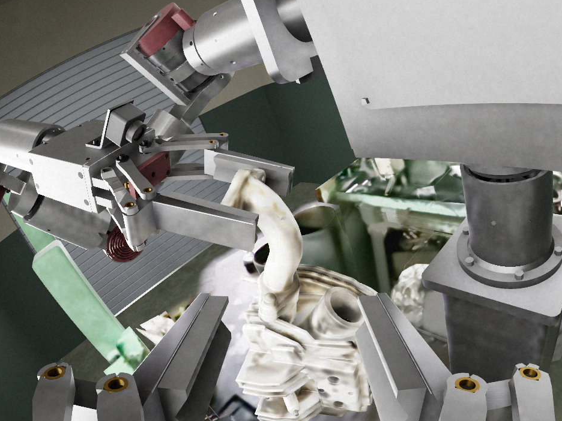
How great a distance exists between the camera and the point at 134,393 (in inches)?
2.49

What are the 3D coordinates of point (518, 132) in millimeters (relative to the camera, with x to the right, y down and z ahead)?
(170, -60, 208)

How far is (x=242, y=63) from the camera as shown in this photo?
1.463 feet

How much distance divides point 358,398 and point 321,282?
10.5 centimetres

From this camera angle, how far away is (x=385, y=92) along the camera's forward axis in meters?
0.28

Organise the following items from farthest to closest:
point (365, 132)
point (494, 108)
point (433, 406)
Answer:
point (365, 132) > point (494, 108) > point (433, 406)

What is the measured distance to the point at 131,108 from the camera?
23.5cm

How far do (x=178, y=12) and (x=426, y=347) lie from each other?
0.51 meters

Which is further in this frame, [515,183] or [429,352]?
[515,183]

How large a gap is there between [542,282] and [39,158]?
47.8 cm

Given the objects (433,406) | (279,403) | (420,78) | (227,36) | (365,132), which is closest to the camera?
(433,406)

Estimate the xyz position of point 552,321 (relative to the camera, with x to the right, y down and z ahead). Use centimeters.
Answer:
(25.7, 10.2, 24.9)

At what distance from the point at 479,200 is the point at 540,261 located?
0.10 m

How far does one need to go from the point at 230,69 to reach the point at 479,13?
35.6cm

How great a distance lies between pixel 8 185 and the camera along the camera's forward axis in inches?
12.57

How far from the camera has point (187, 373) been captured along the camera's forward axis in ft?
0.27

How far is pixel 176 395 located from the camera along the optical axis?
0.07 m

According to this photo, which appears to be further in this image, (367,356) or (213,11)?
(213,11)

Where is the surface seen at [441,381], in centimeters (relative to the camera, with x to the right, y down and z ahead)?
(4.0, 4.2, 7.3)

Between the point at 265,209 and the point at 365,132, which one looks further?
the point at 365,132

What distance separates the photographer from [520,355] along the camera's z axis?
12.40 inches

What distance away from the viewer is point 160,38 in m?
0.45

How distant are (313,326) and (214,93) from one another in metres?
0.42
